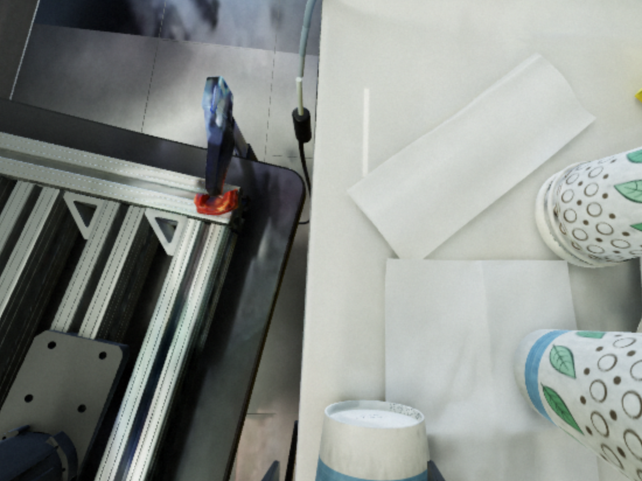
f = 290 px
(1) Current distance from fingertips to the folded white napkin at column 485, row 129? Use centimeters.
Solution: 26 cm
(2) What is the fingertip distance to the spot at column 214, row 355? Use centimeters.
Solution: 20 cm
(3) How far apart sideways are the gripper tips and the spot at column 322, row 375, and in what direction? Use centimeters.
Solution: left by 2 cm
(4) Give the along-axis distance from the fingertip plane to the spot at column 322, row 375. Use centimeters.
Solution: 6 cm
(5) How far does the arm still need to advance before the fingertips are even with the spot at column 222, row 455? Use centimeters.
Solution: 13 cm
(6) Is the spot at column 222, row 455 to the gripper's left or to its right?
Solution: left
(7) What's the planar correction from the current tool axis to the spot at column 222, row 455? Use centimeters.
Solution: left by 12 cm, down by 8 cm
